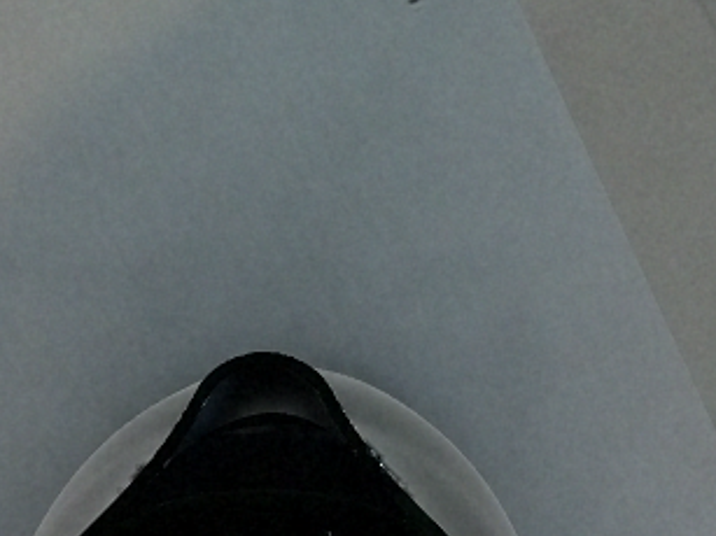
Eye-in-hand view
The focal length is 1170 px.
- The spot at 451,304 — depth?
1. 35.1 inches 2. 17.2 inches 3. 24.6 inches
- 2
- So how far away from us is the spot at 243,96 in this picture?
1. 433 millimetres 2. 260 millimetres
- 1
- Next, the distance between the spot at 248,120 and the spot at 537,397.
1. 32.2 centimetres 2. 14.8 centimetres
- 2
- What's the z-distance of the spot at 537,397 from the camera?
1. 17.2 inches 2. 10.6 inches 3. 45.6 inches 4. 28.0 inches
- 1
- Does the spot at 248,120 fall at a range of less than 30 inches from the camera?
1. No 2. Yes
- 2
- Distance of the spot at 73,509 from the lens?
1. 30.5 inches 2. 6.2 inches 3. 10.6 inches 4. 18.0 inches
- 3
